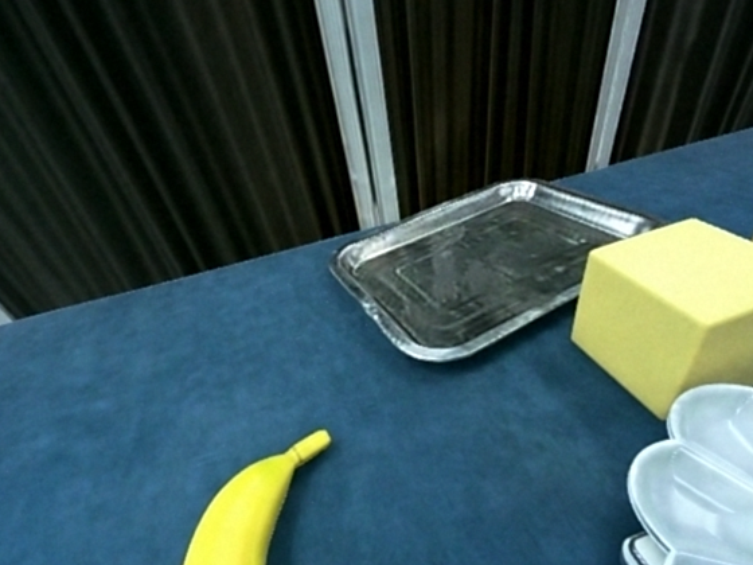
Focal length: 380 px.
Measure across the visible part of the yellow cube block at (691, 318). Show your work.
True size ≈ 10.4 cm
Endpoints: (653, 412), (727, 232)
Apparent size = √((727 - 653)² + (412 - 232)²) = 195 px
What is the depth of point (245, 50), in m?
0.388
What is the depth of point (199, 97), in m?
0.400
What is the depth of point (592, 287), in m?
0.220
